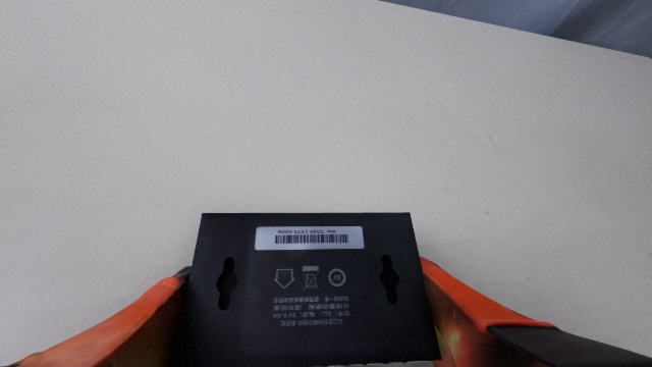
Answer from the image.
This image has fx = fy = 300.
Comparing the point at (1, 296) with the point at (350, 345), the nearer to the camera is the point at (350, 345).
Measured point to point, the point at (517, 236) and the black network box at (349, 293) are 16.1 centimetres apart.
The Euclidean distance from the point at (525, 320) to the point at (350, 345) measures 4.9 centimetres.
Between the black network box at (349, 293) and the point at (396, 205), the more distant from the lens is the point at (396, 205).
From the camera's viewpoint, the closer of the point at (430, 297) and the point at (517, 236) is the point at (430, 297).
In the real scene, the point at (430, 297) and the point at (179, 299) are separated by 8.3 centimetres, point to point.
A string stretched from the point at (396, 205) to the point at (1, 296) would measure 18.9 centimetres.
